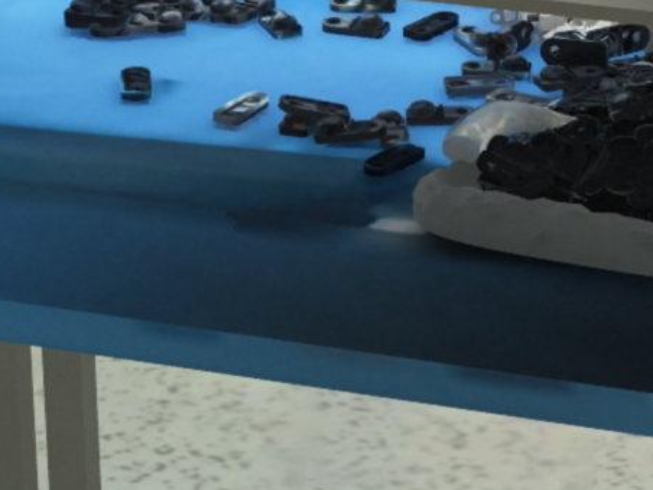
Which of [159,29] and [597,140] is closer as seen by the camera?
[597,140]

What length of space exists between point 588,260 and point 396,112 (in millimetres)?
231

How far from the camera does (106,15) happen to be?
2.487 metres

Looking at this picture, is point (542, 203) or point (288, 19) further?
point (288, 19)

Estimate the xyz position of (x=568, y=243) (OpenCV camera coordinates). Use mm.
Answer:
(134, -1, 2150)

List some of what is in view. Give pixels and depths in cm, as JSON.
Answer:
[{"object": "grey container", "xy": [565, 227], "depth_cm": 215.0}, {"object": "black bracket", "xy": [398, 158], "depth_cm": 228.4}]

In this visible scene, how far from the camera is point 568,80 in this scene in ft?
7.767

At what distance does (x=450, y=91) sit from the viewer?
238.2cm

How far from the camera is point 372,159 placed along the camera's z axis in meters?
2.279

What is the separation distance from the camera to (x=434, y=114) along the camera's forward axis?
234.5cm

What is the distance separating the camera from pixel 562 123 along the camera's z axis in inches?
88.65

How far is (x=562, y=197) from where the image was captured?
7.169ft

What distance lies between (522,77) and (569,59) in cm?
3.2

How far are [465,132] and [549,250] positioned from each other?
106 millimetres

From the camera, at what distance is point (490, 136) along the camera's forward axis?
2.238 metres

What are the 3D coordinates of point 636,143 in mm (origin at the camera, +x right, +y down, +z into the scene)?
(176, -57, 2195)

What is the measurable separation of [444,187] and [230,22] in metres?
0.354

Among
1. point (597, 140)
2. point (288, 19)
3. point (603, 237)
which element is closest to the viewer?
point (603, 237)
